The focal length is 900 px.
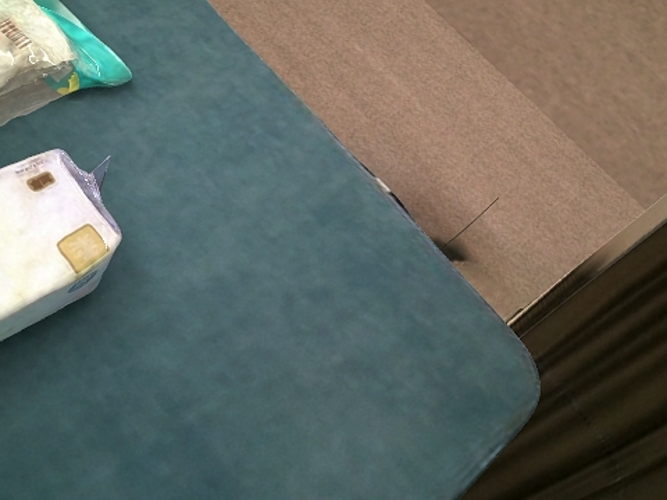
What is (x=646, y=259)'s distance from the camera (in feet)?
3.327

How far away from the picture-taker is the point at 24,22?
0.763 metres

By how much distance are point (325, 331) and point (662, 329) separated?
0.423 metres

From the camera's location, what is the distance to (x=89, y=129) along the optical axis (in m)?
0.787

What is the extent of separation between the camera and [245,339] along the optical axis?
2.401 feet

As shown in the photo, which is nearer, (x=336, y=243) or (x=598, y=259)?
(x=336, y=243)

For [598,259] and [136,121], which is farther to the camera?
[598,259]

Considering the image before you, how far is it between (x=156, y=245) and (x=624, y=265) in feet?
1.876

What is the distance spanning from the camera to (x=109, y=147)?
2.573ft

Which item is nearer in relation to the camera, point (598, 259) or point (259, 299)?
point (259, 299)

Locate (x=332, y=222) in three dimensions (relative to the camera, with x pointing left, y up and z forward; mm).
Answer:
(1, 25, 824)

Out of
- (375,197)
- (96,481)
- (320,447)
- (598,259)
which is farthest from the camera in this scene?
(598,259)

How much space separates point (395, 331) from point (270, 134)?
0.736 ft

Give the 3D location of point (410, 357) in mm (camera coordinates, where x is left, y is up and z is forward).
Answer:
(-66, -93, 776)

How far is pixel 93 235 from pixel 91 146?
0.180 metres

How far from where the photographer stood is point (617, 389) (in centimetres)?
104.1

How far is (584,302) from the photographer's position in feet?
3.663

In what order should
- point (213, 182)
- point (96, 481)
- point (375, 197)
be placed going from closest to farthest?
point (96, 481) < point (213, 182) < point (375, 197)

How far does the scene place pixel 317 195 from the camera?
0.834 meters

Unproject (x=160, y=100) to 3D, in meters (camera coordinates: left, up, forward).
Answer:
(0.160, 0.138, 0.830)

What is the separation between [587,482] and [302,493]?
0.529m

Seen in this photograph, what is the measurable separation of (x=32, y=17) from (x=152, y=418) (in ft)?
1.187

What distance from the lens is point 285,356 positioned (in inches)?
28.99
